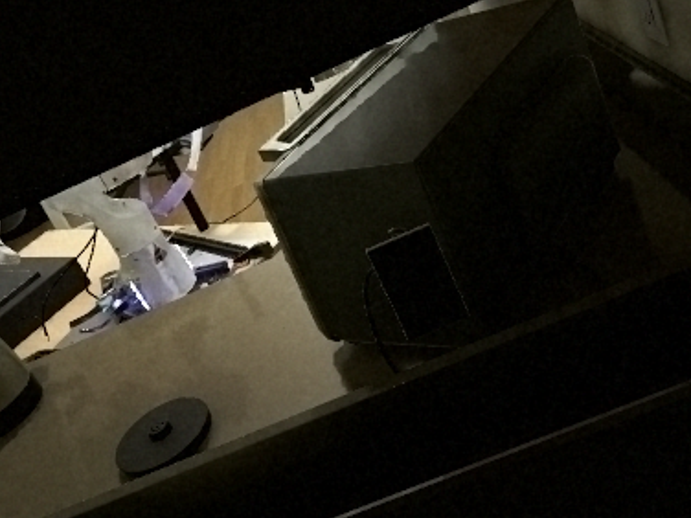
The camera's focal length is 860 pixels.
**Question:** Is pixel (476, 359) more than 200 centimetres from where the picture was taken? Return a boolean.
**Answer:** false

**Question:** Is pixel (401, 177) more than 60 centimetres from where the picture was taken? Return a boolean.
**Answer:** true

**Question:** Is pixel (2, 70) more than 50 centimetres from where the picture was taken? Return a boolean.
**Answer:** true

**Question:** Is pixel (660, 144) more than 220 centimetres from where the picture was taken? Return a boolean.
**Answer:** false

